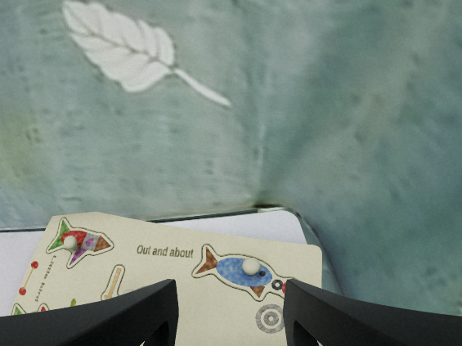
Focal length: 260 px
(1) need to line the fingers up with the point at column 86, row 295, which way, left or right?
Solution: left
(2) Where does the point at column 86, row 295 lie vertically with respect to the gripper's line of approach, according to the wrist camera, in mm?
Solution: down: 51
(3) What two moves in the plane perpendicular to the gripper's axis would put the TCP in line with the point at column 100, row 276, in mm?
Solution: left: 91; down: 42
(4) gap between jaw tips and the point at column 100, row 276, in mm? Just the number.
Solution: 124
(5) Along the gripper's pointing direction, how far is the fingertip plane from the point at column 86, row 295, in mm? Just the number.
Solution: 62
